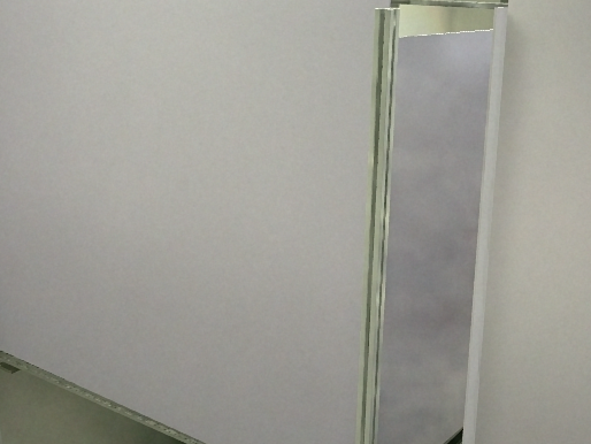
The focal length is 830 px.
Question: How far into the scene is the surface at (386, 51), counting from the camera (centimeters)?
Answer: 131 centimeters

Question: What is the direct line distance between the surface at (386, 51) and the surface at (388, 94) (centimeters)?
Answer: 7 centimeters

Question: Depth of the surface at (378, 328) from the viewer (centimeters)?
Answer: 147 centimeters

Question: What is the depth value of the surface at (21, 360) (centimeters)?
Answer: 224 centimeters

